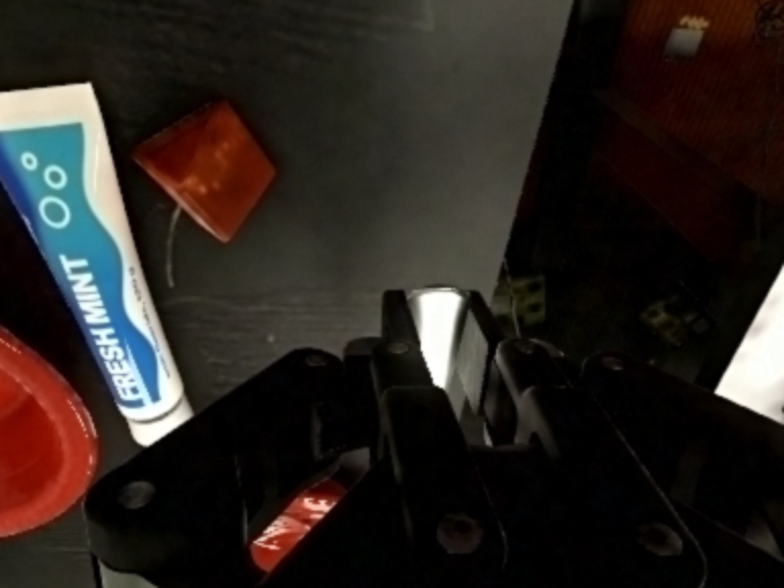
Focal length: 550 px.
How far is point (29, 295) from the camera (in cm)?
27.6
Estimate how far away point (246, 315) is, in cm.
29.0
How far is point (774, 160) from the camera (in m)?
1.05
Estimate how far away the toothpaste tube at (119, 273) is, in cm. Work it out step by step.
Real size ~ 15.8 cm
Opposite edges: (21, 90), (182, 391)
Size in the image = sqrt((182 - 21)**2 + (391 - 90)**2) = 341 px
Distance from the camera = focal length * real size / size in the image = 550 * 15.8 / 341 = 25.5 cm
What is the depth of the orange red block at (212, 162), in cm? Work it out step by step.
Real size ~ 4.6 cm
Opposite edges: (174, 124), (253, 203)
Size in the image = sqrt((253 - 174)**2 + (203 - 124)**2) = 112 px
Distance from the camera = focal length * real size / size in the image = 550 * 4.6 / 112 = 22.6 cm
